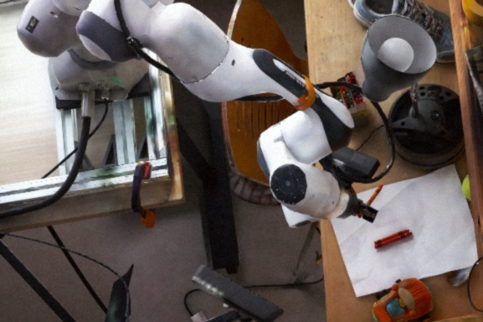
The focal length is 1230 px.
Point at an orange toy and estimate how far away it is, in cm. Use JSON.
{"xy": [389, 312], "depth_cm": 240.3}
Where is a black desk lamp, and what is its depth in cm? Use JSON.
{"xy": [439, 118], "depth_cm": 245.9}
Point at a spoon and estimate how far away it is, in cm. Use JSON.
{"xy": [452, 278], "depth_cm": 243.8}
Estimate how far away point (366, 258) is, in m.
2.491
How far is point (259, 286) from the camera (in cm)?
326.6
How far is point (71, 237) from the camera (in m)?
3.403
